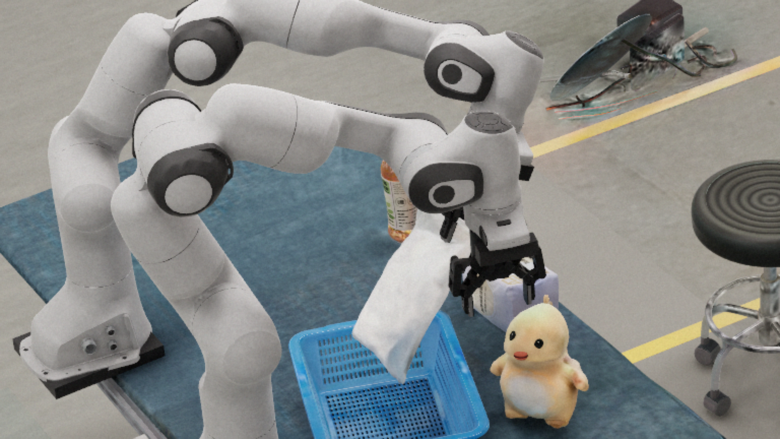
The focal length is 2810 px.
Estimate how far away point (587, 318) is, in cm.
599.2
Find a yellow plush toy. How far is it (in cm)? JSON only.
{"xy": [543, 394], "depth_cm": 445.3}
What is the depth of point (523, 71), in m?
4.352
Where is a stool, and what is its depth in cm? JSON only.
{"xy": [749, 189], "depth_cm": 554.6}
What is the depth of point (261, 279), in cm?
490.7
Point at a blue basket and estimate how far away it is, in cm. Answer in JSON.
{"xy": [462, 395], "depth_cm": 445.6}
